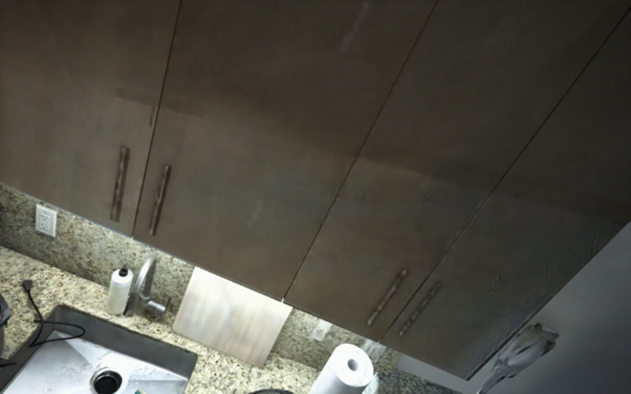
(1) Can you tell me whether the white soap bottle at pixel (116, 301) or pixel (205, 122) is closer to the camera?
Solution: pixel (205, 122)
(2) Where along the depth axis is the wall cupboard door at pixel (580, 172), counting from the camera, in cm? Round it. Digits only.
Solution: 78
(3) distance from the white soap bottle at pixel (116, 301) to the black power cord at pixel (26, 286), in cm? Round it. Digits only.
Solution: 30
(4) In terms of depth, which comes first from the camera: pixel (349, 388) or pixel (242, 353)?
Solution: pixel (349, 388)
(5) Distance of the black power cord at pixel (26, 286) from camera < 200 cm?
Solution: Yes.
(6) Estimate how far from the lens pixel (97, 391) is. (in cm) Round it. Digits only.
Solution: 147
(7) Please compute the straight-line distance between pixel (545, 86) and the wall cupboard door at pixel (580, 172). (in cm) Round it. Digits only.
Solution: 19
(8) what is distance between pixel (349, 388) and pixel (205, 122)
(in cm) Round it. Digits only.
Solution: 92
